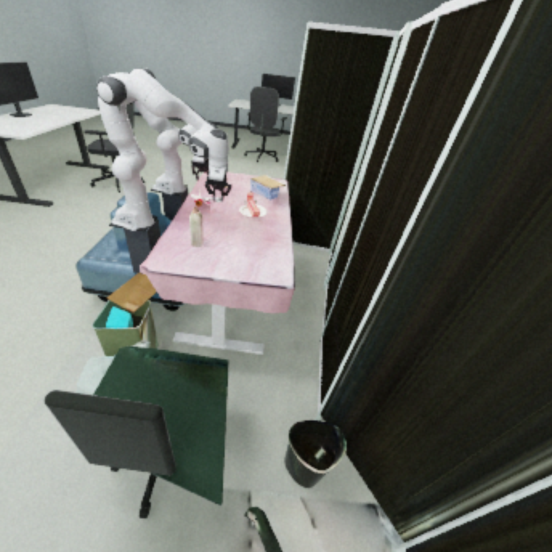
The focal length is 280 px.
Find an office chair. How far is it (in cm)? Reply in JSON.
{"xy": [172, 411], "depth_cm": 110.3}
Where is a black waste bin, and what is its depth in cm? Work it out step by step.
Pixel: (323, 438)
Endpoints: (288, 471), (334, 425)
Span in pixels = √((334 − 288)² + (471 − 425)²) = 65 px
Physical span ≈ 30.7 cm
Distance from the camera = focal length × physical span ÷ span in pixels = 280 × 30.7 ÷ 65 = 132.2 cm
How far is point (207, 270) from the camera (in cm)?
133.4
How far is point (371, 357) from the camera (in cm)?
104.1
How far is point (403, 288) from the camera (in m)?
0.85
